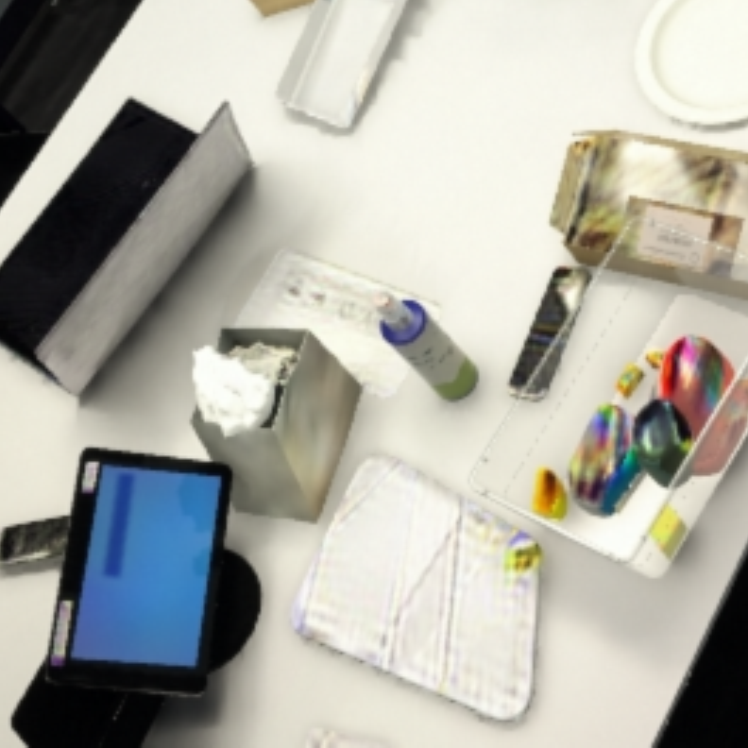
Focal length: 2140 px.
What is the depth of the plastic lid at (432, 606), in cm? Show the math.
Physical span ≈ 19.2 cm
Edge pixels: (401, 679), (478, 504)
Span in the image = √((478 - 401)² + (679 - 504)²) = 191 px
Distance from the camera = focal length · physical span / span in the image = 2140 · 19.2 / 191 = 215.1 cm
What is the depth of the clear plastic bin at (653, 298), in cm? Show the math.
Physical span ≈ 33.2 cm
Edge pixels: (560, 535), (731, 249)
Span in the image = √((731 - 560)² + (535 - 249)²) = 333 px
Distance from the camera = focal length · physical span / span in the image = 2140 · 33.2 / 333 = 213.4 cm
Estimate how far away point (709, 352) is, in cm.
207.8
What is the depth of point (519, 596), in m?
2.102
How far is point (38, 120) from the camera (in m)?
3.917
